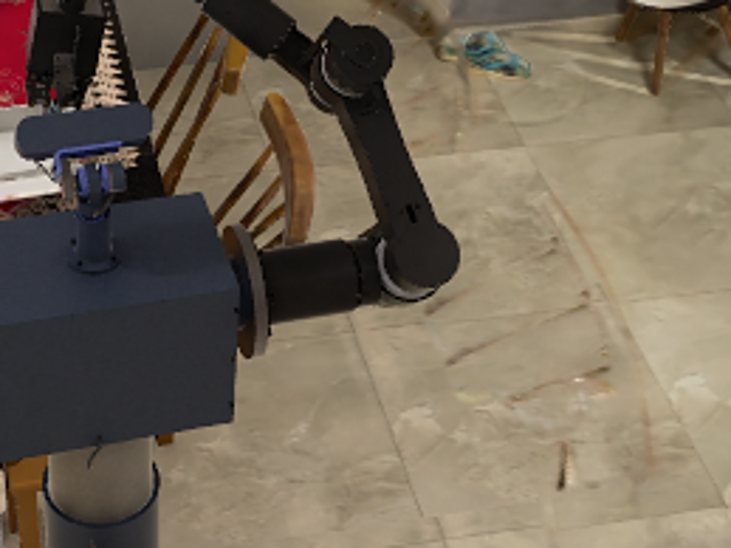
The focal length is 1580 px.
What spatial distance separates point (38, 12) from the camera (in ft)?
6.541

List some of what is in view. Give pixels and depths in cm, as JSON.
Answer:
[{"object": "wooden chair", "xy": [292, 187], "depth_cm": 244.3}]

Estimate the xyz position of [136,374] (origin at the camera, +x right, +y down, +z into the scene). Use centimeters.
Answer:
(-26.8, 11.8, 184.5)

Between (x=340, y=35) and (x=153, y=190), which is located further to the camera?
(x=153, y=190)

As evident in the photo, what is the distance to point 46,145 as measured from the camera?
67.63 inches

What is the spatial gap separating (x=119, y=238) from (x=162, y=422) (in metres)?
0.235

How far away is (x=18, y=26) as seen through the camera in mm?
2424

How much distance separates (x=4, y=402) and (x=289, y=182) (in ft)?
2.578

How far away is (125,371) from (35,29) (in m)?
0.487

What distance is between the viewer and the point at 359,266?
1943 mm

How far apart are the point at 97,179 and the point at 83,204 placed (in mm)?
40

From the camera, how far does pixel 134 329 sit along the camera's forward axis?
1.795m

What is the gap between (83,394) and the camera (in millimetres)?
1838

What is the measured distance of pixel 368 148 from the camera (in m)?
1.913

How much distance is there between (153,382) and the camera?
186.3 cm

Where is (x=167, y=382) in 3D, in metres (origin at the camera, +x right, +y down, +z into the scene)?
(-0.234, 0.129, 1.871)

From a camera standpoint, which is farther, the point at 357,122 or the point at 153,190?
the point at 153,190
